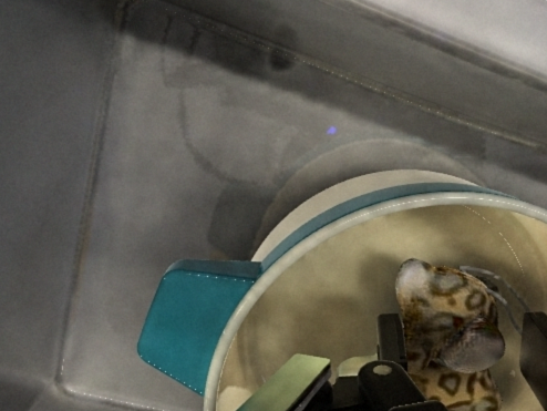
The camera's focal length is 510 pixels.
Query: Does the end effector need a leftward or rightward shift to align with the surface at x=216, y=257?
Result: left
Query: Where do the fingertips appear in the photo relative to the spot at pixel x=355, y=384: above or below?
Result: above
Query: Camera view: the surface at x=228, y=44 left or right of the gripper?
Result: left
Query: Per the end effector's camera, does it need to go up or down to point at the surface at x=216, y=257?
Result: up
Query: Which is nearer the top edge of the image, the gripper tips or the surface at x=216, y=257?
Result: the surface at x=216, y=257
